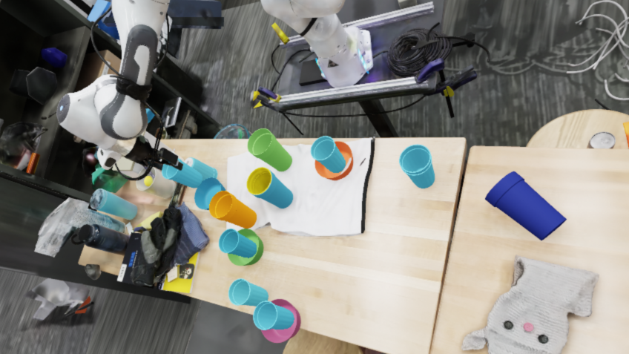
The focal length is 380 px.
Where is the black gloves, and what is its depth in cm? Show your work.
Pixel: (166, 237)
Edges: (149, 286), (171, 205)
Size in pixels = √((171 − 149)² + (286 − 205)²) = 84 px
True size ≈ 29.6 cm
Distance from the camera = focal length × true size / size in pixels = 380 × 29.6 / 84 = 133.9 cm
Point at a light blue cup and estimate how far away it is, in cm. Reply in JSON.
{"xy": [320, 148], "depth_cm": 112.6}
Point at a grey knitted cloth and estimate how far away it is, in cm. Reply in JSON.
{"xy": [535, 317], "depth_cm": 81.7}
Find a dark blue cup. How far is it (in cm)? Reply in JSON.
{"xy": [529, 204], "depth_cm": 83.5}
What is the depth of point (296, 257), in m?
1.158
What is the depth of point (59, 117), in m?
0.890
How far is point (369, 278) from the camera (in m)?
1.032
